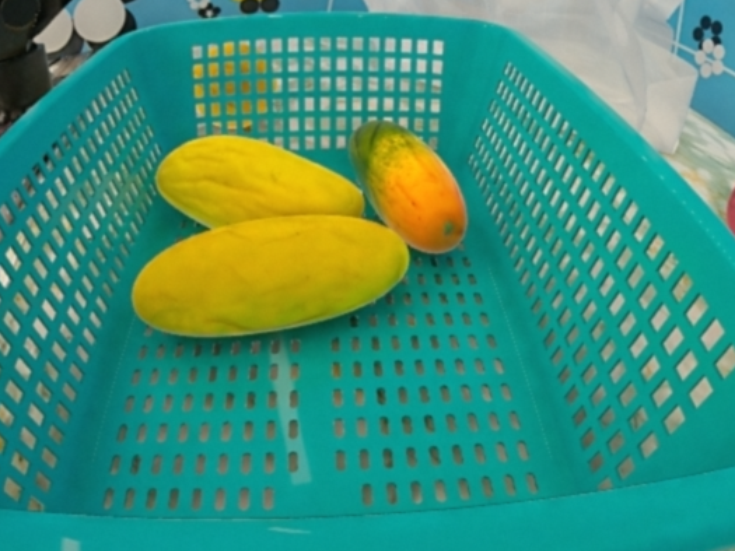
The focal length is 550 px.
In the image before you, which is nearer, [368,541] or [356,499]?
[368,541]

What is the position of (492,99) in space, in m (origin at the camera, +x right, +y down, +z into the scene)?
(0.078, -0.114, 0.332)

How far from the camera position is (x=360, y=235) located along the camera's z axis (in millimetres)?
235

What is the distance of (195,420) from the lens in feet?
0.681

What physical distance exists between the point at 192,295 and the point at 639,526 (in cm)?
18.4

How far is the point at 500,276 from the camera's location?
282 millimetres

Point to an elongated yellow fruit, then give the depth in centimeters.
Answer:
[206,299], 21.4 centimeters

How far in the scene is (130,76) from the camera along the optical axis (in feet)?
0.997

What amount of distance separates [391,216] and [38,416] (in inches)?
7.75

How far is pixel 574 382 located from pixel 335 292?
0.344 feet

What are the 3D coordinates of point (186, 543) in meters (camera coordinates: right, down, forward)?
(-0.026, 0.037, 0.068)

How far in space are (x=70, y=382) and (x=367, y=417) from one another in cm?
12.3

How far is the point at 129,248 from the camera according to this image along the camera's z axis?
0.273 m

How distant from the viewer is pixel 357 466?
0.193 m

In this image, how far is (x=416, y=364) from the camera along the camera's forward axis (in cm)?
23.9

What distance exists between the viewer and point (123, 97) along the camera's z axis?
292 millimetres

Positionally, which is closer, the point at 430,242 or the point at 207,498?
the point at 207,498

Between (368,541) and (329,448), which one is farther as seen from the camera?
(329,448)

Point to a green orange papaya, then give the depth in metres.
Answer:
[391, 157], 0.284 metres
